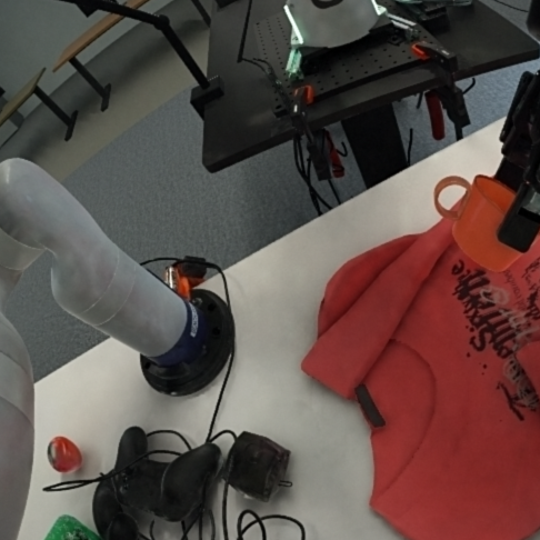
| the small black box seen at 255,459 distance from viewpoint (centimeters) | 37.5 |
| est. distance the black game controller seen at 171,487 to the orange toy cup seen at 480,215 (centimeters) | 39.7 |
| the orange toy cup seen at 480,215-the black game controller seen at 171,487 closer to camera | orange toy cup |
